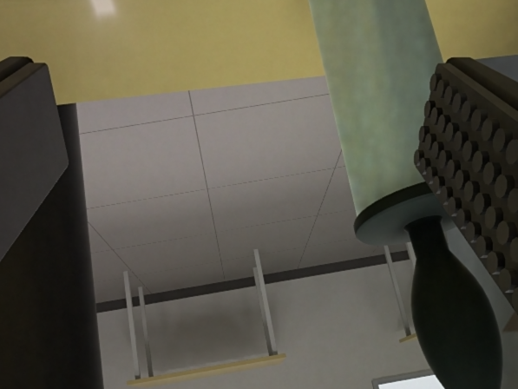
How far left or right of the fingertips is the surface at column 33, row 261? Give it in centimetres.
left: 15.4
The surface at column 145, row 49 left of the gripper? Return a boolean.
true
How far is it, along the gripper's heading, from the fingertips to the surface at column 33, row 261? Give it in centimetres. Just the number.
19.2
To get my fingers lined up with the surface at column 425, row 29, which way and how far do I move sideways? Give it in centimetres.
right: 7.7
